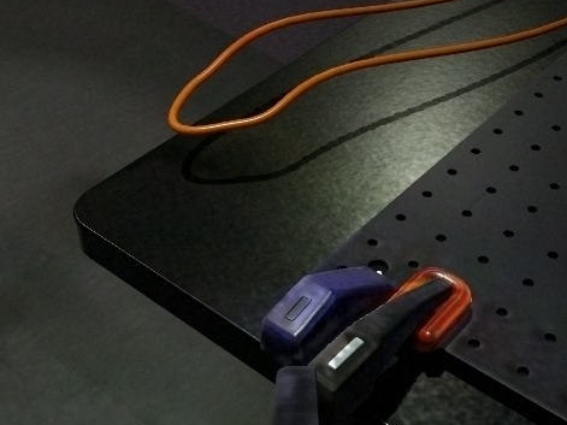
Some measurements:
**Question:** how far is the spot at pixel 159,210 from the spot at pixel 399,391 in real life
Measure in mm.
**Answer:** That's roughly 177 mm.

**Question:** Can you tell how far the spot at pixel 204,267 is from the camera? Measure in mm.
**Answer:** About 466 mm from the camera.

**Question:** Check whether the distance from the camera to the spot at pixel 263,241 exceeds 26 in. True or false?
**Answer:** False.

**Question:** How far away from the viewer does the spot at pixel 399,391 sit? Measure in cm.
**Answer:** Depth: 40.4 cm.

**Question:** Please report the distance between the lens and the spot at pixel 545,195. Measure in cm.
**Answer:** It's 48.7 cm away.

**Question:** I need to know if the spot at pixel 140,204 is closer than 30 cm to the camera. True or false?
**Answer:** False.

